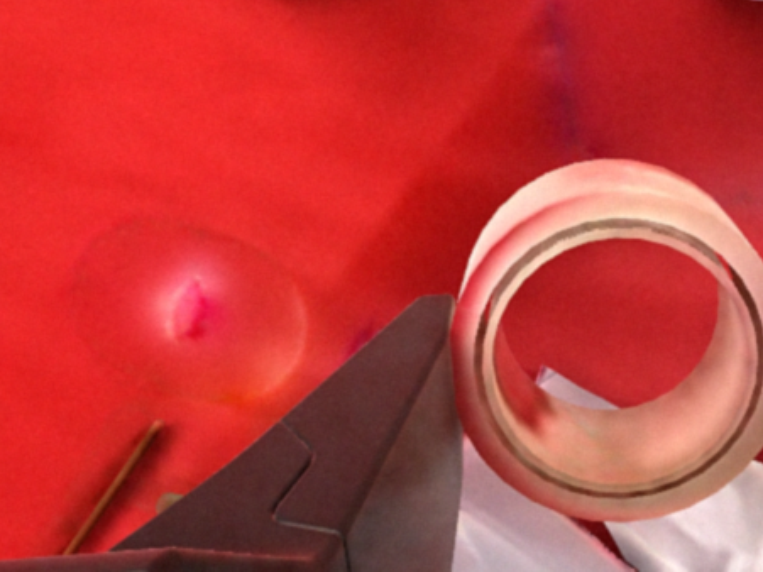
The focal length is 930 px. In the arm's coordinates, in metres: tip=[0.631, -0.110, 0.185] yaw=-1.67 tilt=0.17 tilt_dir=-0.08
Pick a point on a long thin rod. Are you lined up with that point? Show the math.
Long thin rod: pixel (129, 466)
Where the gripper would land: (548, 170)
Offset right in the image: about -0.103 m
Offset up in the image: about -0.063 m
Image right, in the arm's axes = (cos(yaw), sin(yaw)) = (cos(-1.67), sin(-1.67)) = (-0.099, -0.995)
Image up, in the arm's axes = (-sin(yaw), cos(yaw)) = (0.995, -0.099)
Move = offset right * image right + offset up * image up = -0.103 * (-0.099, -0.995) + (-0.063) * (0.995, -0.099) = (-0.052, 0.109) m
New position = tip + move = (0.631, -0.110) + (-0.052, 0.109) = (0.579, -0.001) m
Distance to move = sqrt((-0.052)^2 + 0.109^2) = 0.121 m
Lined up (within 0.02 m)? 0.121 >= 0.02, so no
